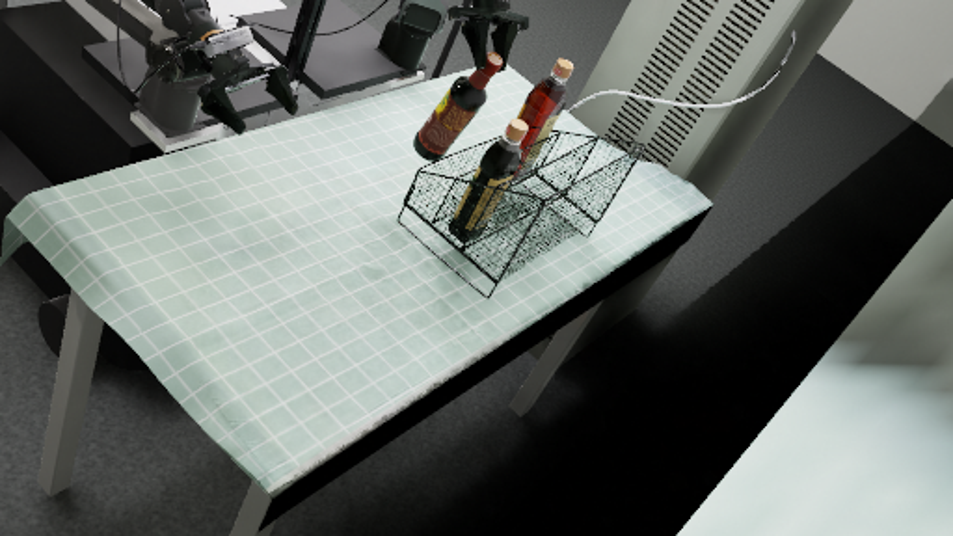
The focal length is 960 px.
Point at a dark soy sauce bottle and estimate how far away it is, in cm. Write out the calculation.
Pixel: (447, 131)
Opposite edges: (445, 94), (474, 116)
Apparent size = √((474 - 445)² + (116 - 94)²) = 36 px
Real size ≈ 6.1 cm
Depth = focal length · real size / apparent size = 960 · 6.1 / 36 = 162.7 cm
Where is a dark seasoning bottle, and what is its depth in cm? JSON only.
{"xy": [503, 157], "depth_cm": 157.4}
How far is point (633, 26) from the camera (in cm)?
223.7
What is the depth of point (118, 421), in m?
2.084
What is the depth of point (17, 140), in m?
2.191
